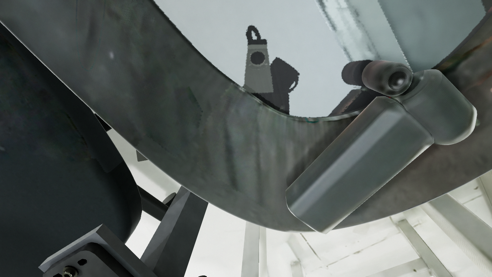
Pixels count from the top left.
**Question:** Depth to the spot at 428,117, please. Give it in m.
**Answer:** 0.153 m

**Question:** how much left or right till im lined up with the spot at 118,94
Give it in m.
**Answer:** left by 0.111 m

**Question:** Alignment to the spot at 428,117, two components please: lateral and vertical. Give it in m.
**Answer:** right by 0.100 m; up by 0.038 m

**Question:** The spot at 105,211 - right of the hand or not? Reply YES or NO.
**Answer:** NO

**Question:** Report the spot at 118,94's offset above or below the gripper's aim line in the end effector's frame. Give it in m.
**Answer:** up by 0.042 m

